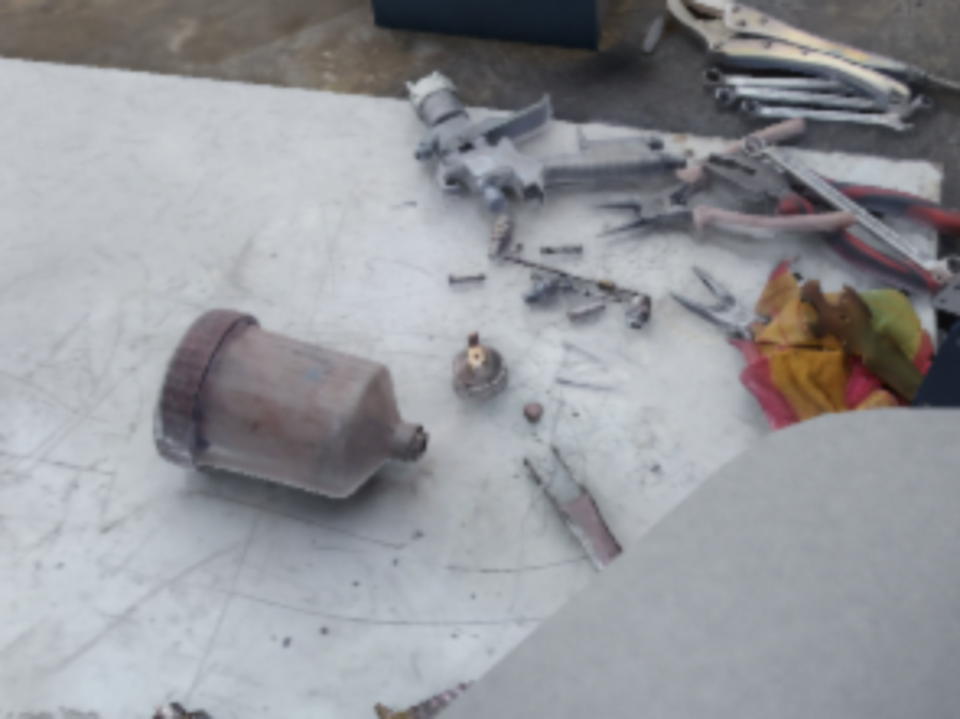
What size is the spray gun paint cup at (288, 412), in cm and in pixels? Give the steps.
Actual span: about 13.0 cm
Opposite edges: (202, 387), (424, 452)
Span in the image = sqrt((424 - 202)^2 + (452 - 387)^2) = 231 px
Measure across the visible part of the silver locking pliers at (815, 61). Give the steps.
Actual span: about 20.8 cm
Opposite edges: (667, 12), (910, 93)
Span in the image = sqrt((910 - 667)^2 + (93 - 12)^2) = 256 px
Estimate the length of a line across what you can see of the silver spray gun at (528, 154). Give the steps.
Actual span: about 19.7 cm
Opposite edges: (413, 150), (686, 160)
Span in the image = sqrt((686 - 413)^2 + (160 - 150)^2) = 273 px
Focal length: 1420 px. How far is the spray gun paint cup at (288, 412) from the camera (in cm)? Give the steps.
Distance from the camera = focal length * actual span / span in the image = 1420 * 13.0 / 231 = 79.9 cm
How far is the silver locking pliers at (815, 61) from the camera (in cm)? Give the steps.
Distance from the camera = focal length * actual span / span in the image = 1420 * 20.8 / 256 = 115.4 cm
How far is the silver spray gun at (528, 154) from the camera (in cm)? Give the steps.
Distance from the camera = focal length * actual span / span in the image = 1420 * 19.7 / 273 = 102.5 cm
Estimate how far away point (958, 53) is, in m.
1.148
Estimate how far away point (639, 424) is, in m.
0.900
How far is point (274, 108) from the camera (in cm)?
106.8
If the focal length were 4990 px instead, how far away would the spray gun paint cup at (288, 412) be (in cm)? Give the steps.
Distance from the camera = focal length * actual span / span in the image = 4990 * 13.0 / 231 = 280.8 cm
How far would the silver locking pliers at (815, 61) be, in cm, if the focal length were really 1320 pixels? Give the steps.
Distance from the camera = focal length * actual span / span in the image = 1320 * 20.8 / 256 = 107.2 cm
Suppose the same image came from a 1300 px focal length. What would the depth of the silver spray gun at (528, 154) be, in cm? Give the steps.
Distance from the camera = focal length * actual span / span in the image = 1300 * 19.7 / 273 = 93.8 cm
